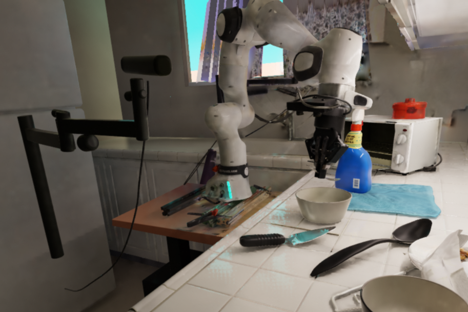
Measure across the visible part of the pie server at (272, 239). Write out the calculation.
Physical size: about 19.2 cm
Opposite edges: (239, 243), (323, 234)
Size in pixels = sqrt((323 - 239)^2 + (243 - 234)^2) = 84 px
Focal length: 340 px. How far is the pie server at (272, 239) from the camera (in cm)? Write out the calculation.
Depth = focal length * physical size / size in pixels = 340 * 19.2 / 84 = 77.7 cm
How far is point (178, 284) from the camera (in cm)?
63.5
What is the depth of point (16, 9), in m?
1.537
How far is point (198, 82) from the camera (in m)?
2.566
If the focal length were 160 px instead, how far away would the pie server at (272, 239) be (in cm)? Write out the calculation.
Depth = focal length * physical size / size in pixels = 160 * 19.2 / 84 = 36.6 cm
